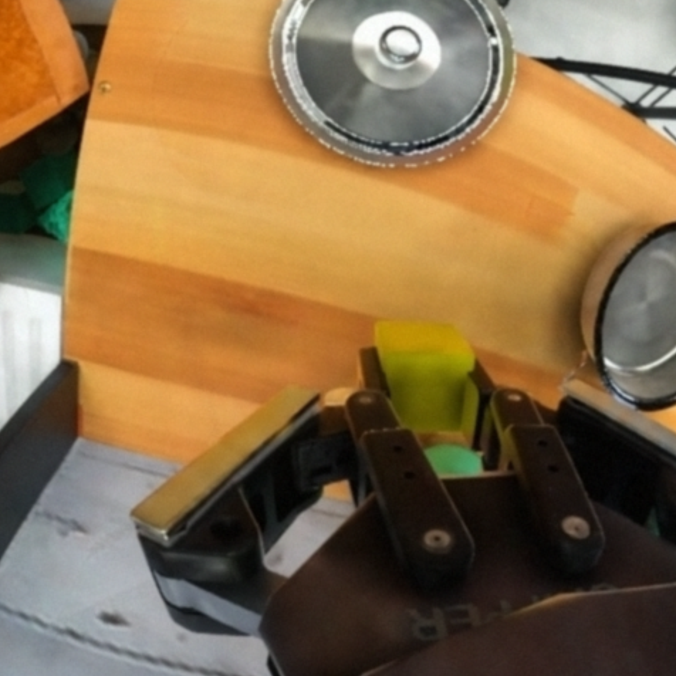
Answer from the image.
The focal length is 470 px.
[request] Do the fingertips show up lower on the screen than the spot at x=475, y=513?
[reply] no
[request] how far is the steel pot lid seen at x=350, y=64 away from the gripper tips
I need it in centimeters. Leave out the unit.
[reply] 12
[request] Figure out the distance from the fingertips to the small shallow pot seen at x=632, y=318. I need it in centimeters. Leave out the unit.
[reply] 14
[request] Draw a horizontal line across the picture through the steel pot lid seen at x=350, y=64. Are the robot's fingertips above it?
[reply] no
